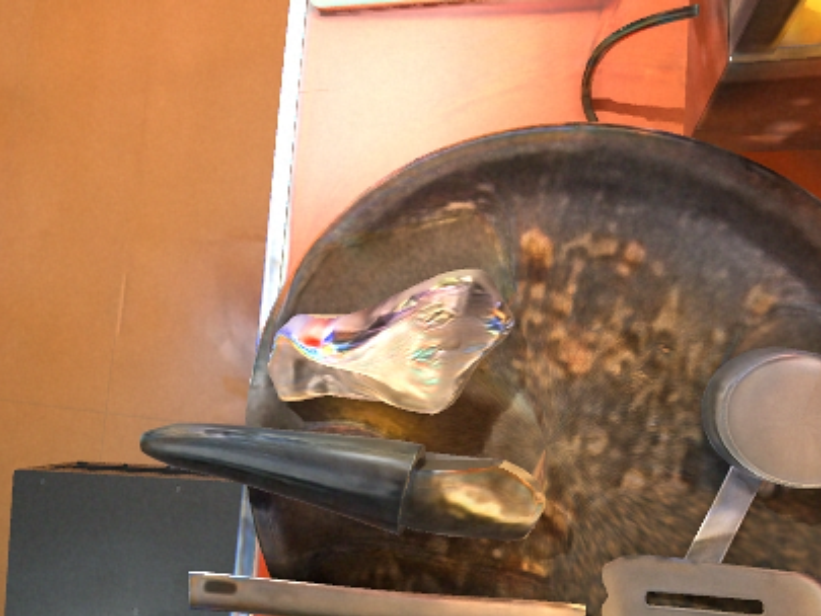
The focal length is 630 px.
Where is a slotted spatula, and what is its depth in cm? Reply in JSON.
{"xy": [633, 576], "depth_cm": 33.1}
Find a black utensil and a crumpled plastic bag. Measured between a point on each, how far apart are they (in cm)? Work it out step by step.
Black utensil: pixel (404, 485), depth ≈ 30.4 cm
Crumpled plastic bag: pixel (327, 351), depth ≈ 30.9 cm
Difference across the image ≈ 7.4 cm
Depth difference = 30.9 − 30.4 = 0.5 cm
Distance = √(difference across the image² + depth difference²) = √(7.4² + 0.5²) = 7.4 cm
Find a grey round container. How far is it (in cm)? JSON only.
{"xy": [749, 422], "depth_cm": 29.2}
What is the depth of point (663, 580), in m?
0.32
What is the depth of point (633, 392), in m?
0.34
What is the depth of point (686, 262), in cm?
33.7
